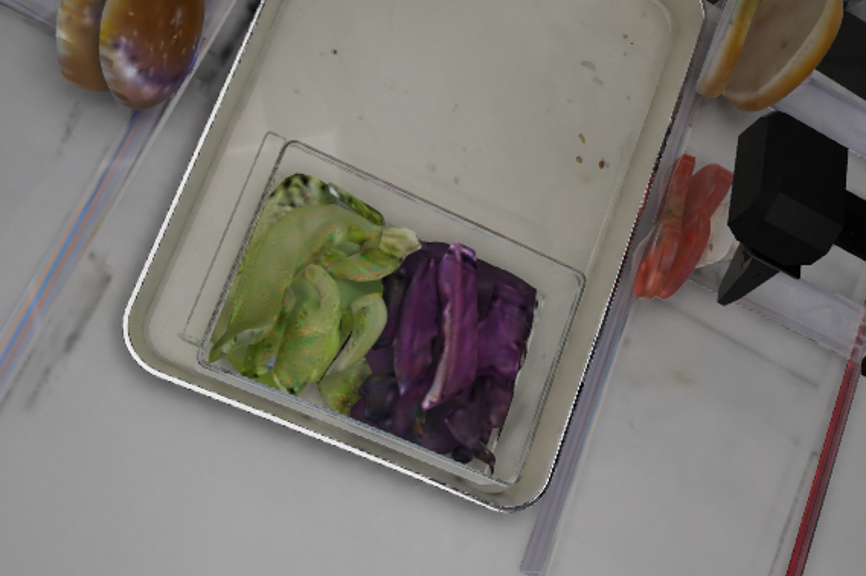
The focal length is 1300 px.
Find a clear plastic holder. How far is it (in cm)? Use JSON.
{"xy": [770, 300], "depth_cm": 83.6}
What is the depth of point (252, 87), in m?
0.75
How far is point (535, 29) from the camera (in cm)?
81.2
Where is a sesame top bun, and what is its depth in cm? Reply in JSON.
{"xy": [160, 44], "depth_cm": 66.8}
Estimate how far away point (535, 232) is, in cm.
79.1
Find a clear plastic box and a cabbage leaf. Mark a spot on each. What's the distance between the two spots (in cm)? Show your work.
Clear plastic box: at (519, 435), depth ≈ 73.3 cm
Cabbage leaf: at (459, 267), depth ≈ 74.2 cm
Gap across the image ≈ 10.1 cm
Depth gap = 74.2 - 73.3 = 0.9 cm
Straight-line distance = sqrt(gap across the image^2 + depth gap^2) = sqrt(10.1^2 + 0.9^2) = 10.1 cm
